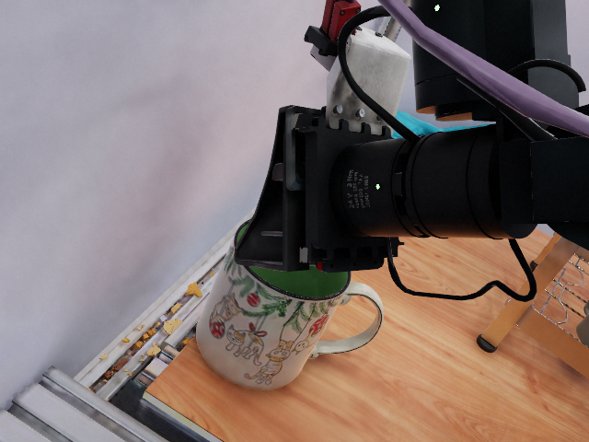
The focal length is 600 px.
Range to the container seen at [234, 329]?
A: 308 millimeters
B: 473 millimeters
C: 727 millimeters
D: 1117 millimeters

B

Range to point [446, 122]?
A: 202 millimeters
B: 596 millimeters
C: 347 millimeters
D: 1022 millimeters

D

Range to the silver metal dish rack seen at [547, 337]?
A: 920 millimeters
B: 629 millimeters

B

Range to point [312, 159]?
A: 99 millimeters
B: 185 millimeters
C: 348 millimeters
D: 654 millimeters

C

Range to point [14, 241]?
A: 711 millimeters
B: 324 millimeters

B

Range to point [287, 351]?
A: 1029 millimeters
B: 2210 millimeters
C: 479 millimeters

C

Of point [535, 80] and point [176, 278], is the latter farther from the camera?
A: Yes
B: No

A

